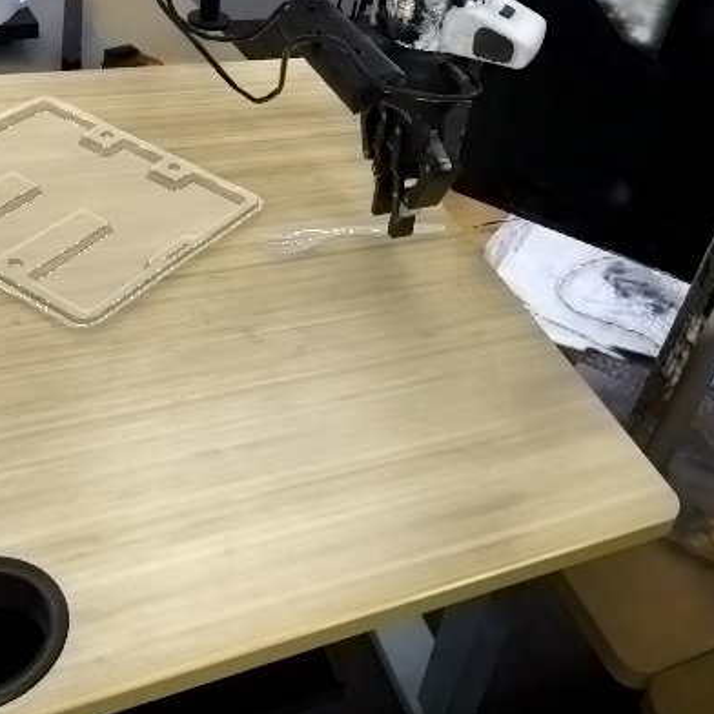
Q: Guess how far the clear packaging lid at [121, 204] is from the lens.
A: approx. 887 mm
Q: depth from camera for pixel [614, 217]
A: approx. 895 mm
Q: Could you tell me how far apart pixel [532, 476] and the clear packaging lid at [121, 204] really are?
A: approx. 422 mm
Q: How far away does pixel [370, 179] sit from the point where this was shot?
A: approx. 976 mm
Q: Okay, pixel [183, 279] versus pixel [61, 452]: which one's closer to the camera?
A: pixel [61, 452]
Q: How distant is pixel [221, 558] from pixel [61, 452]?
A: approx. 131 mm
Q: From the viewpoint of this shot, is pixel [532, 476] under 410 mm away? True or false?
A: false
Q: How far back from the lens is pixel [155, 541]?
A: approx. 645 mm
